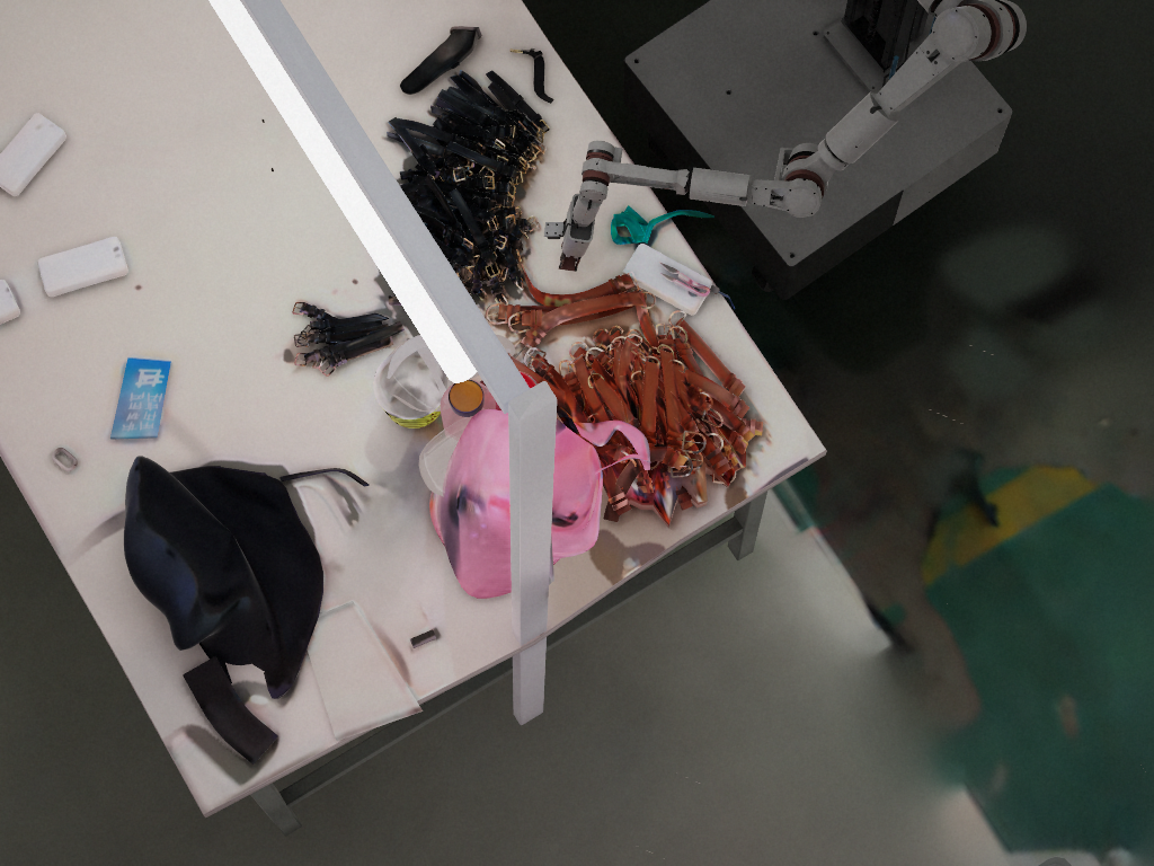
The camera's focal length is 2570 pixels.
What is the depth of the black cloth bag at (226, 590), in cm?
444.7
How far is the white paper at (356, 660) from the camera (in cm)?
452.8
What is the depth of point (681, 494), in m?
4.462
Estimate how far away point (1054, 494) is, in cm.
531.2
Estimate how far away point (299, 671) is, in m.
4.417
